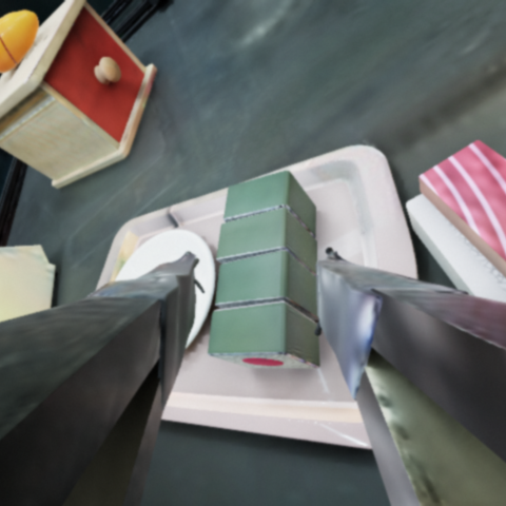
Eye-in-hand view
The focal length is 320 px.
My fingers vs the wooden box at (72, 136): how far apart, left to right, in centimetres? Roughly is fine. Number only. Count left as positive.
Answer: 18
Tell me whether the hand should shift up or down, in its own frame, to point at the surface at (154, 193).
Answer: down
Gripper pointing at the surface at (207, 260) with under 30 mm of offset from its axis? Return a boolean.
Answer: False
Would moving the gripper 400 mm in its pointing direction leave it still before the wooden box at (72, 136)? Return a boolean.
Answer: False
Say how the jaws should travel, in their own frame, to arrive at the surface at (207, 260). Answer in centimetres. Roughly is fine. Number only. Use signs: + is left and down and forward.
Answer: [2, 5, 10]
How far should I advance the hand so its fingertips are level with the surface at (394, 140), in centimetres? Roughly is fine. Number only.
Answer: 11
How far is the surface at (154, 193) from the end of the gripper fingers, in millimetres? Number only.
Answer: 233
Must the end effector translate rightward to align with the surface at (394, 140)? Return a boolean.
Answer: True
